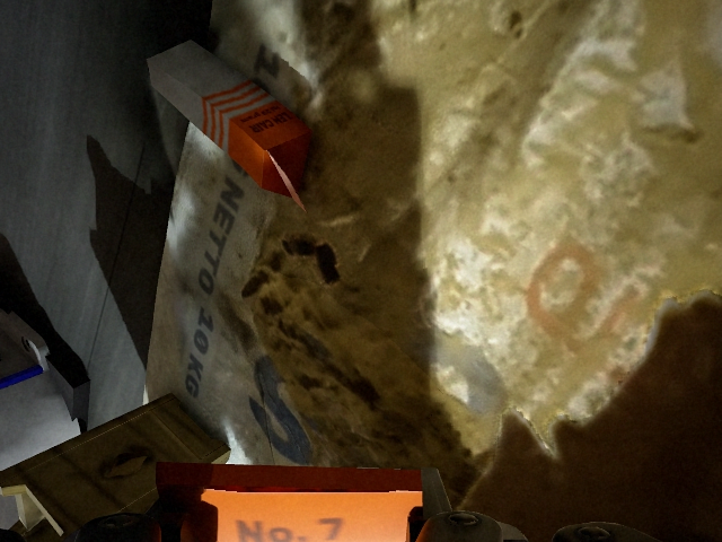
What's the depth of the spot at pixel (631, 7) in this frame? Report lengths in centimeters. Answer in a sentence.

The depth of the spot at pixel (631, 7) is 26.0 cm.

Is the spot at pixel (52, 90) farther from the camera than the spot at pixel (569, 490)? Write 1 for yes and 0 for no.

1

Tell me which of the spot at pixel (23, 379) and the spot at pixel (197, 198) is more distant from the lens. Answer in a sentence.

Seen from the camera, of the spot at pixel (23, 379) and the spot at pixel (197, 198) the further one is the spot at pixel (23, 379).

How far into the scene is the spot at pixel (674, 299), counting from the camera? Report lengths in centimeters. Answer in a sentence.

From the viewpoint of this photo, the spot at pixel (674, 299) is 28.9 cm away.

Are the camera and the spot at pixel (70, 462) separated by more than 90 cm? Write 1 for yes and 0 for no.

0

